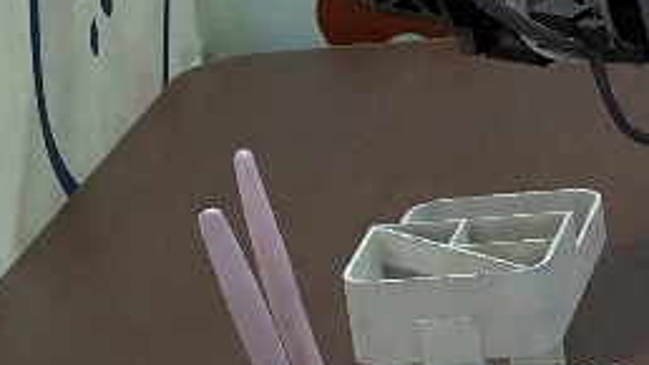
Operator: Find the real distance, not the image one, between the point at (597,343) and the white toothbrush holder @ (514,270). I need it in m. Format: JSON
Robot: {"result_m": 0.26}
Operator: What's the camera depth reading for the white toothbrush holder @ (514,270)? I need it in m. Format: JSON
Robot: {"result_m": 1.72}
Operator: Going by depth from the camera, is the point at (597,343) the nearer one relative to the point at (363,139)? Format: JSON
Robot: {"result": true}
